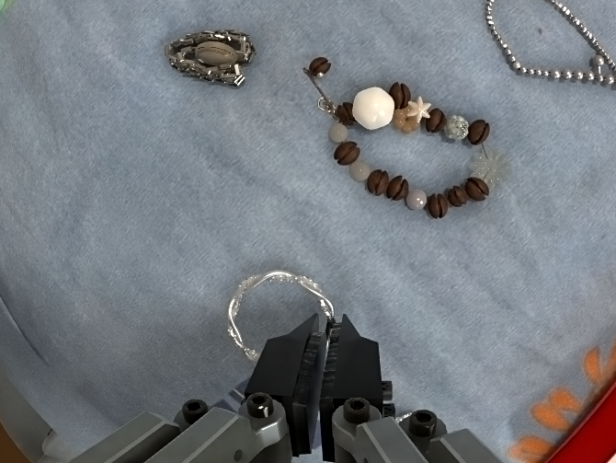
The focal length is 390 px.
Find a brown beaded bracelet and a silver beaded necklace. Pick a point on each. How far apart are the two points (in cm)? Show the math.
Brown beaded bracelet: pixel (371, 116), depth ≈ 15.6 cm
Silver beaded necklace: pixel (553, 72), depth ≈ 15.8 cm
Offset across the image ≈ 8.7 cm
Depth offset = 15.8 − 15.6 = 0.2 cm
Distance = √(offset across the image² + depth offset²) = √(8.7² + 0.2²) = 8.7 cm
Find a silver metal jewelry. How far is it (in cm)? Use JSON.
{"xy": [226, 55], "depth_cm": 15.9}
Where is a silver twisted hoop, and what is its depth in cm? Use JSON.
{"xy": [324, 299], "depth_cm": 13.3}
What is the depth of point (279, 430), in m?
0.068
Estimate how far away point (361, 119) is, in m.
0.159
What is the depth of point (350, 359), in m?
0.095
